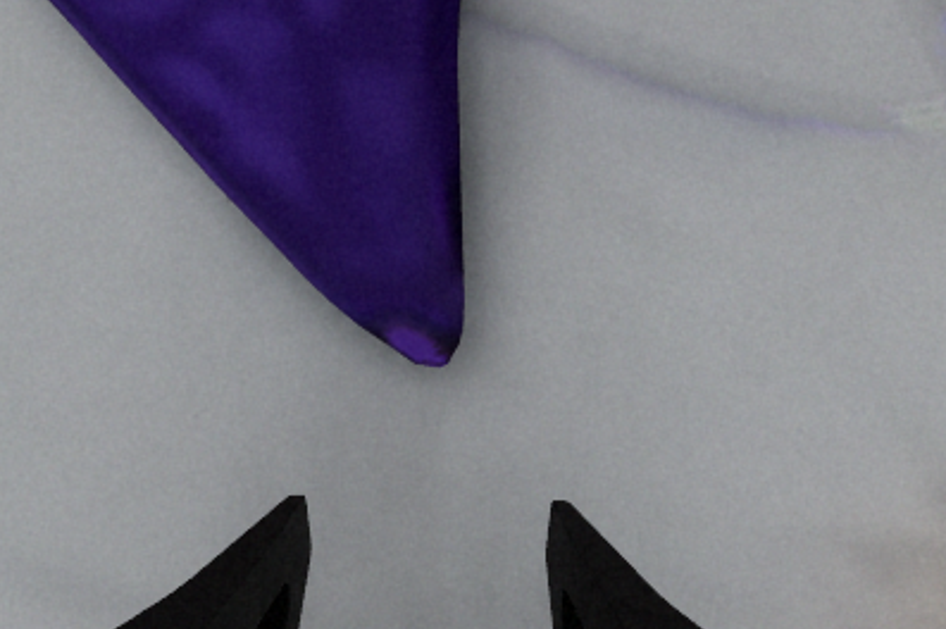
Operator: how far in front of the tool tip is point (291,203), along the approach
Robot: 7.1 centimetres
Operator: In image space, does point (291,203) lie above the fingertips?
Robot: yes
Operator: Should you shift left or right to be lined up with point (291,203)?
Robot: left
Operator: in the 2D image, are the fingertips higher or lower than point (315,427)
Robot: lower
